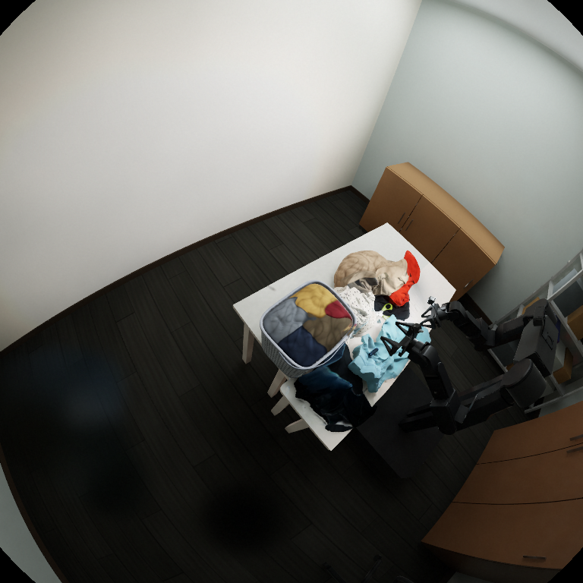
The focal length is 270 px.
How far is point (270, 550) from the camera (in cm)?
110.1
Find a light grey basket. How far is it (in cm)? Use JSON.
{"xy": [266, 342], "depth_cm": 96.8}
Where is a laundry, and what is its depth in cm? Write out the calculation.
Position in the image: (289, 325)
Edges: (287, 299), (330, 349)
Span in the image = √((330 - 287)² + (349 - 299)²) = 66 px
True span ≈ 24.5 cm
Distance from the camera = focal length × true span / span in the image = 270 × 24.5 / 66 = 100.2 cm
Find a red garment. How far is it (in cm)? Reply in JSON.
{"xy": [402, 294], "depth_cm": 129.8}
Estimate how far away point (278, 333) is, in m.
0.910
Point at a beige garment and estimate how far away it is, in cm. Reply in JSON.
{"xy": [373, 276], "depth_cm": 123.4}
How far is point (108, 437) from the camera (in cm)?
129.1
